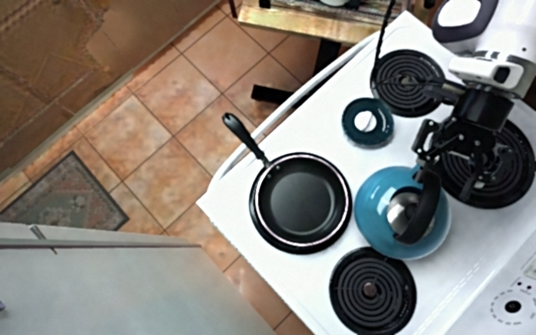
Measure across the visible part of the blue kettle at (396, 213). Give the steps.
Actual size ≈ 19.4 cm
Opposite edges: (355, 223), (448, 202)
Apparent size = sqrt((448 - 355)^2 + (223 - 202)^2) = 95 px
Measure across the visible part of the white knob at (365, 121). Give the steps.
Actual size ≈ 5.2 cm
Opposite edges: (355, 124), (375, 119)
Apparent size = sqrt((375 - 355)^2 + (124 - 119)^2) = 21 px
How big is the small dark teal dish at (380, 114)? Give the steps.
Actual size ≈ 12.9 cm
Opposite edges: (341, 121), (394, 121)
Apparent size = 394 - 341 = 53 px
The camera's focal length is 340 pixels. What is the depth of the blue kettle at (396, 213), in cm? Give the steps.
Distance from the camera = focal length * actual size / apparent size = 340 * 19.4 / 95 = 69.4 cm
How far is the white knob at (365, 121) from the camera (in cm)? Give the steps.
Distance from the camera = focal length * actual size / apparent size = 340 * 5.2 / 21 = 84.2 cm
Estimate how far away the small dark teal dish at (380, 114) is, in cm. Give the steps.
Distance from the camera = focal length * actual size / apparent size = 340 * 12.9 / 53 = 82.8 cm
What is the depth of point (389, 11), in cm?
72.7
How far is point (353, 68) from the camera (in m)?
0.880
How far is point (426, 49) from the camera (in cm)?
88.6
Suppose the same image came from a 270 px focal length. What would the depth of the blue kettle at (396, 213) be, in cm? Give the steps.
Distance from the camera = focal length * actual size / apparent size = 270 * 19.4 / 95 = 55.1 cm
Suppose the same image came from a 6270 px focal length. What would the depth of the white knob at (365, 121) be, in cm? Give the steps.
Distance from the camera = focal length * actual size / apparent size = 6270 * 5.2 / 21 = 1552.6 cm
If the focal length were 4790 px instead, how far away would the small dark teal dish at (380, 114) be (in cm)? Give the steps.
Distance from the camera = focal length * actual size / apparent size = 4790 * 12.9 / 53 = 1165.9 cm
